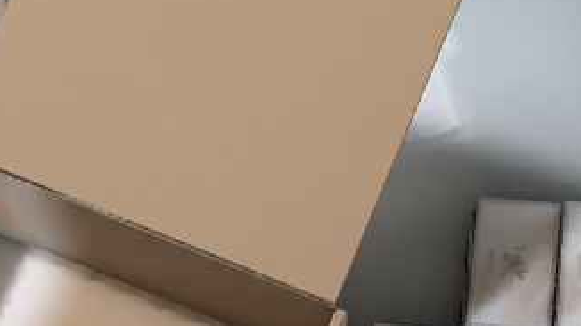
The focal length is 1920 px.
Distance of point (350, 66) from the lens? The depth is 1081 mm.
I'd like the distance from the camera to point (332, 100). That's 1083 mm.
Please report the distance between the lens and point (259, 81). That's 1093 mm.
So how far away from us is point (166, 262) in this picture? Depth: 1136 mm.
